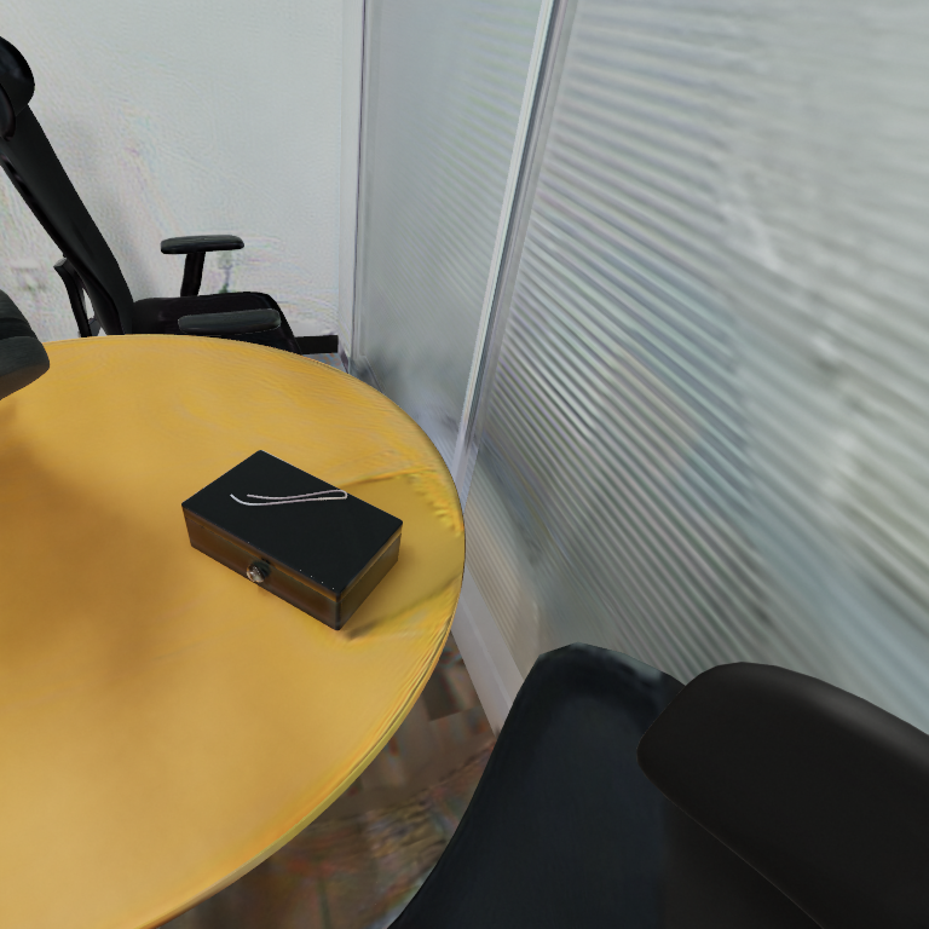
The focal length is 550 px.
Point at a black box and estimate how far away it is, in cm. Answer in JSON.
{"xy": [333, 559], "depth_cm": 65.5}
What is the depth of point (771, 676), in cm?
28.5
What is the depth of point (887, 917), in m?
0.28
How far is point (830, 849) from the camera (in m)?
0.28
